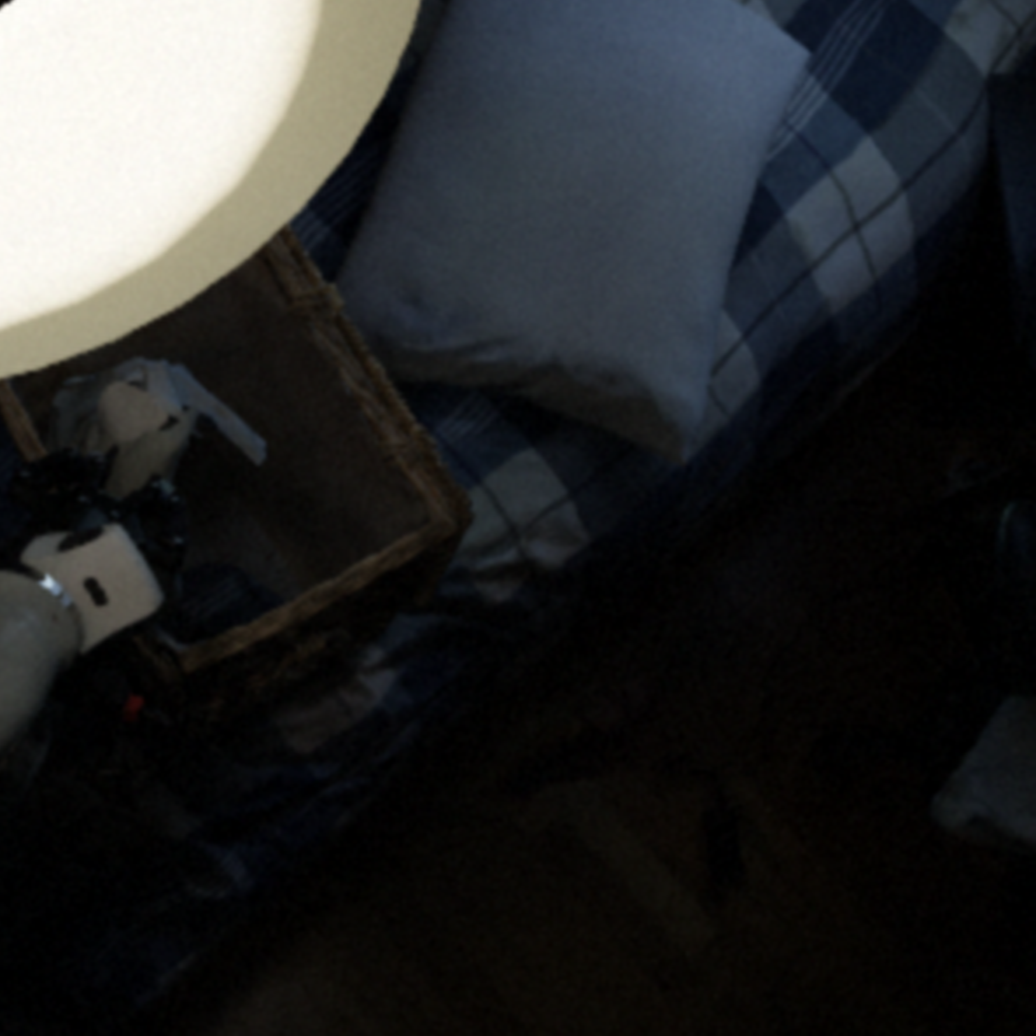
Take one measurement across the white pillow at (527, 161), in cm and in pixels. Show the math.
Actual span ≈ 44.2 cm
Opposite edges: (403, 113), (737, 244)
Span in pixels = √((737 − 403)² + (244 − 113)²) = 359 px
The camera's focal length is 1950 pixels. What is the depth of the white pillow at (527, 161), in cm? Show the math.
Depth = focal length × actual span ÷ span in pixels = 1950 × 44.2 ÷ 359 = 240.1 cm
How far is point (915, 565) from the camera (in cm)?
309.3
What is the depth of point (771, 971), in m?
2.916
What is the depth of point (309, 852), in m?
2.370
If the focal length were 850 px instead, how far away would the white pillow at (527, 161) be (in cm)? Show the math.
Depth = focal length × actual span ÷ span in pixels = 850 × 44.2 ÷ 359 = 104.7 cm
